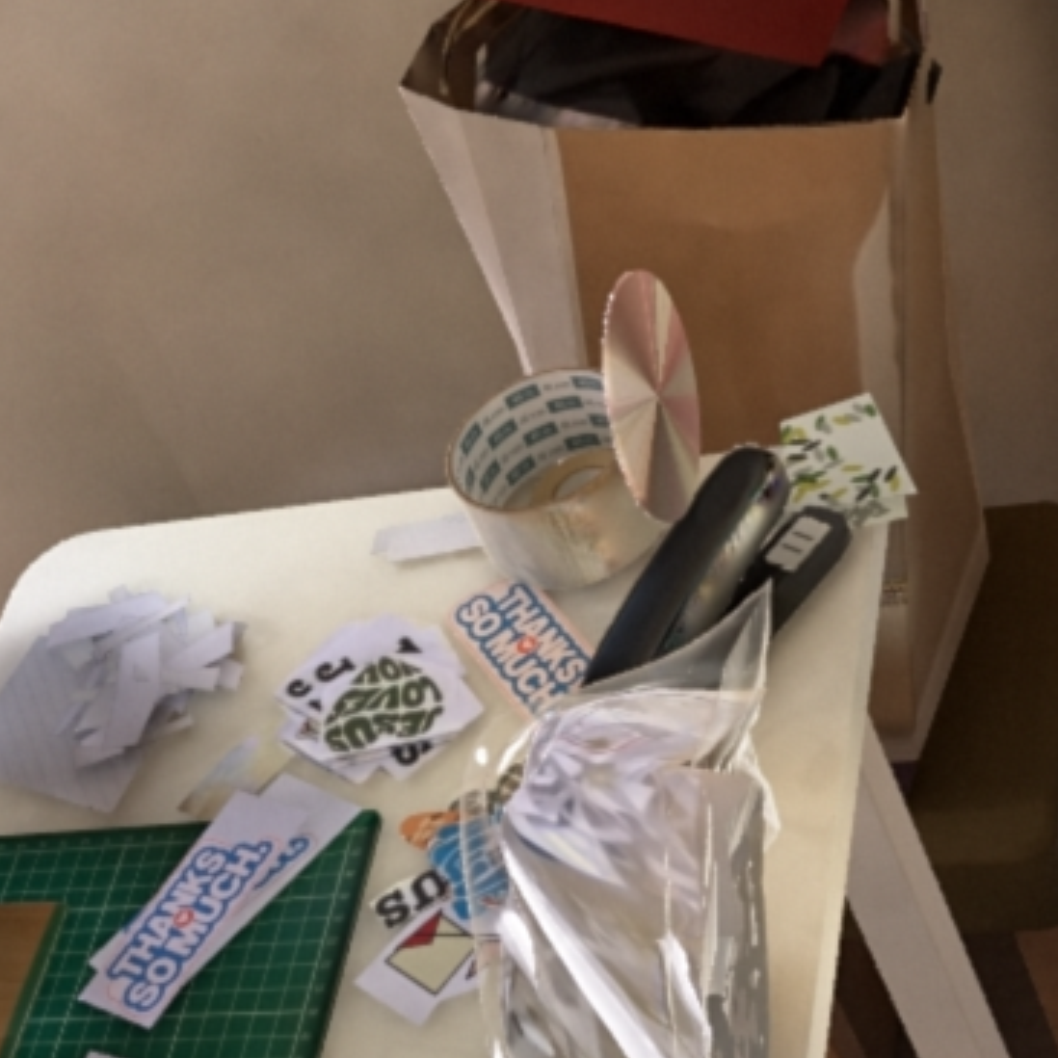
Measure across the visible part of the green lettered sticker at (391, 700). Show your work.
Physical span ~ 6.8 cm
Edge pixels: (303, 723), (464, 682)
Apparent span = sqrt((464 - 303)**2 + (723 - 682)**2) = 166 px
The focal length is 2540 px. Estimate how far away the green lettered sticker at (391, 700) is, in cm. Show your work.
Depth = focal length * physical span / apparent span = 2540 * 6.8 / 166 = 104.0 cm
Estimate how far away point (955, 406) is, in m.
1.242
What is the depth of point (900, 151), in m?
1.057
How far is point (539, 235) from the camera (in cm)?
115.0
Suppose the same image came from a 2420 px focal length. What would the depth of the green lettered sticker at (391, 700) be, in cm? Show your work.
Depth = focal length * physical span / apparent span = 2420 * 6.8 / 166 = 99.1 cm
